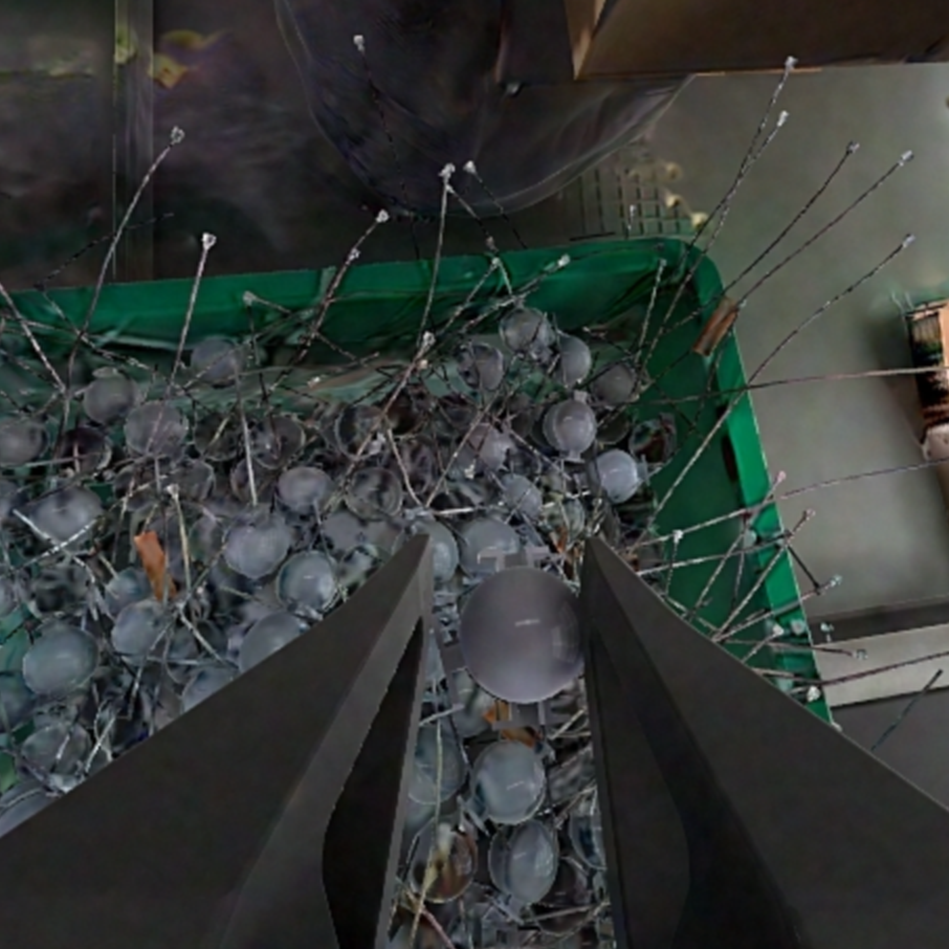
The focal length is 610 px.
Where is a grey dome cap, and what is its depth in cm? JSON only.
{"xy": [512, 639], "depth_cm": 10.4}
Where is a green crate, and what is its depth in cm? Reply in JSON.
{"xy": [59, 627], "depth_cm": 23.9}
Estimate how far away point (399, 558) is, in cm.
9.7
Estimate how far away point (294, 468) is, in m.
0.255
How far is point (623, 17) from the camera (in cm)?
32.8
